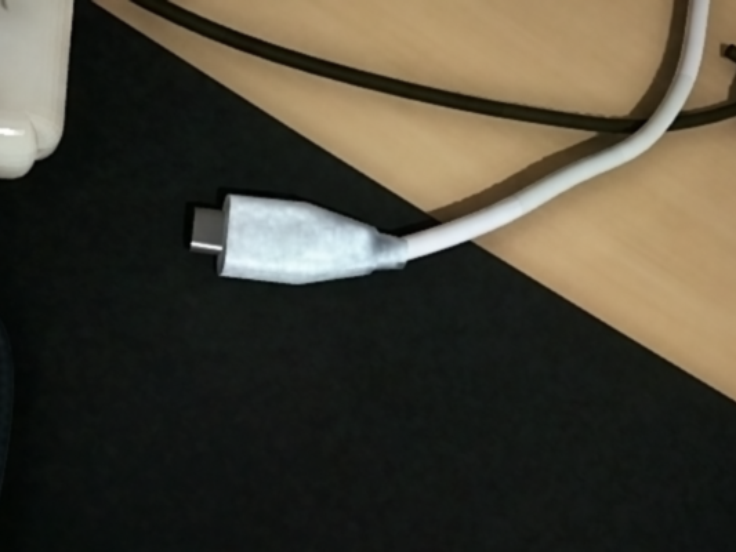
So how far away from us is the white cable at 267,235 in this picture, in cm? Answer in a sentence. Measured from the camera, the white cable at 267,235 is 29.0 cm away.
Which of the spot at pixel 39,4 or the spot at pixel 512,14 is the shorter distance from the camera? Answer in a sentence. Weighing the spot at pixel 39,4 against the spot at pixel 512,14 for camera distance, the nearer is the spot at pixel 39,4.
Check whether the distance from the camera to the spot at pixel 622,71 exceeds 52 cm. nope
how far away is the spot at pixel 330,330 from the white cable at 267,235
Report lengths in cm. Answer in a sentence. The actual distance between the white cable at 267,235 and the spot at pixel 330,330 is close to 3.0 cm.
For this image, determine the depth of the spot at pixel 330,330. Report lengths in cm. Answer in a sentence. From where the picture was taken, the spot at pixel 330,330 is about 30.0 cm away.
